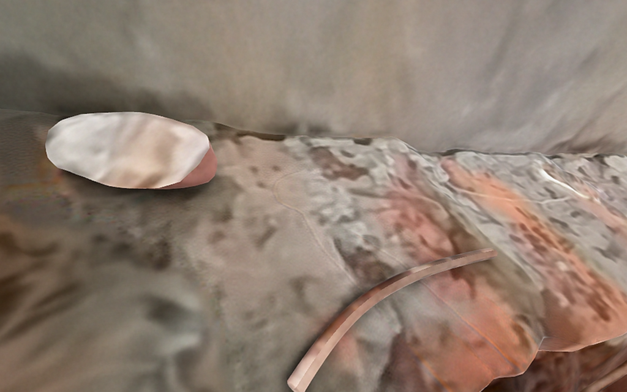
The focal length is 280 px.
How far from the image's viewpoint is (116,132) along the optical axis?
122 millimetres

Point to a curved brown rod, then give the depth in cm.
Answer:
(349,318), 11.7 cm

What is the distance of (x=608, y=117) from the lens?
28.9cm

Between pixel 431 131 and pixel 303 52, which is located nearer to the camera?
pixel 303 52

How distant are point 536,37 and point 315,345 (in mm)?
239

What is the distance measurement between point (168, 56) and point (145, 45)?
0.034 feet

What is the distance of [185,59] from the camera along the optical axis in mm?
145

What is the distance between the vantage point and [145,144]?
0.119 m

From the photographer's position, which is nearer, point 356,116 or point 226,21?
point 226,21

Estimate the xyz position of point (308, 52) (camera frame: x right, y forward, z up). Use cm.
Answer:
(-0.3, 15.5, 8.1)

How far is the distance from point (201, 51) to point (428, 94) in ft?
0.503

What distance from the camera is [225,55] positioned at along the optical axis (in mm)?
148

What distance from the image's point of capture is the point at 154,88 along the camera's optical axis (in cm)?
15.2

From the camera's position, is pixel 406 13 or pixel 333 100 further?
pixel 333 100

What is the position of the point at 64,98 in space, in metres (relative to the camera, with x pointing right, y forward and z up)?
(-0.127, 0.141, 0.050)

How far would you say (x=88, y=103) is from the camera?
0.147m

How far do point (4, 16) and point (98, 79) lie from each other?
0.116 feet

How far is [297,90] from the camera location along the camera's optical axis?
17.1cm
